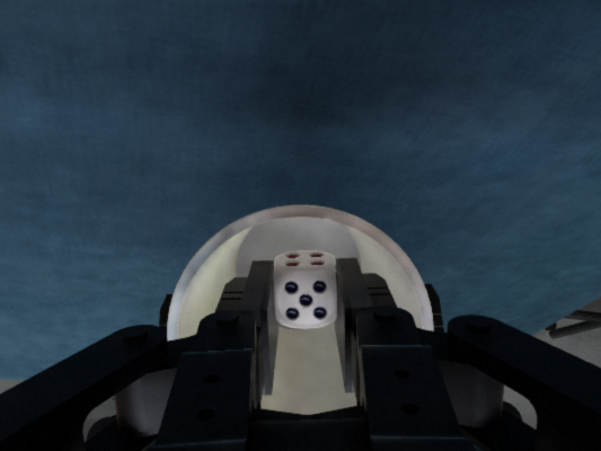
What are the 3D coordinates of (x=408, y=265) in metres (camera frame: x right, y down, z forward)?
(0.030, 0.011, 0.148)

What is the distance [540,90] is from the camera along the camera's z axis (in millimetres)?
210

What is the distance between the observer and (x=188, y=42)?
18.4cm

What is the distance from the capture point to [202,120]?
0.218m

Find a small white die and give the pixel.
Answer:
[303,276]

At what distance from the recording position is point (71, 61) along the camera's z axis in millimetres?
190

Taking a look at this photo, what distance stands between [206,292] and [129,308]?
0.732ft

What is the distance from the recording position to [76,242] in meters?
0.300

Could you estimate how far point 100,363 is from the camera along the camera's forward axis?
9.9 cm

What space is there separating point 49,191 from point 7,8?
105mm

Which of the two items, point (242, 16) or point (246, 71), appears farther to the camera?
point (246, 71)

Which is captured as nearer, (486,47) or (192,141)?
(486,47)

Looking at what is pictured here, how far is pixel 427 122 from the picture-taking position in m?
0.223

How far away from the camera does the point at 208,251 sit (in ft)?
0.480

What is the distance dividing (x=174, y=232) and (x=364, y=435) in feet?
0.757

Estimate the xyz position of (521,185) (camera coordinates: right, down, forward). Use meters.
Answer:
(0.110, -0.020, 0.265)

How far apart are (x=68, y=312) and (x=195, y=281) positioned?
269 mm

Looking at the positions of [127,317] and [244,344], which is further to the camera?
[127,317]
